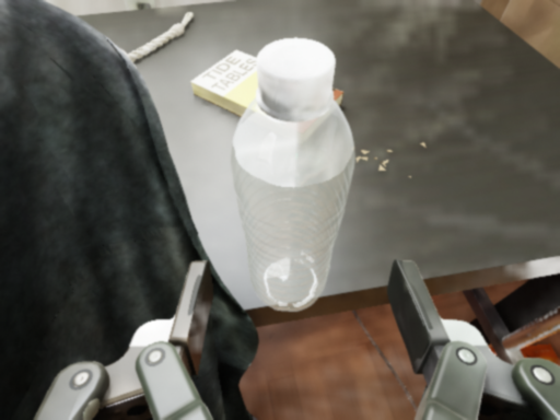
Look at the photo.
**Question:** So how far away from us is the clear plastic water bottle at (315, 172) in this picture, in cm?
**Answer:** 14.0 cm

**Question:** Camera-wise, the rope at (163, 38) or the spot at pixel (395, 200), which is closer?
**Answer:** the spot at pixel (395, 200)

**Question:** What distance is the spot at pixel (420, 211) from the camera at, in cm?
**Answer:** 32.6 cm

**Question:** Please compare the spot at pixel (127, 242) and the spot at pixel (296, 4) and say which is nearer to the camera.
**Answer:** the spot at pixel (127, 242)

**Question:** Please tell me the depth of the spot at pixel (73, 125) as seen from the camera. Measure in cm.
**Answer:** 15.4 cm

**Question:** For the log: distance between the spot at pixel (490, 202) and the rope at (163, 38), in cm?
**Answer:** 48.9 cm

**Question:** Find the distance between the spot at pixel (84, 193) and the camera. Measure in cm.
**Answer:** 17.1 cm

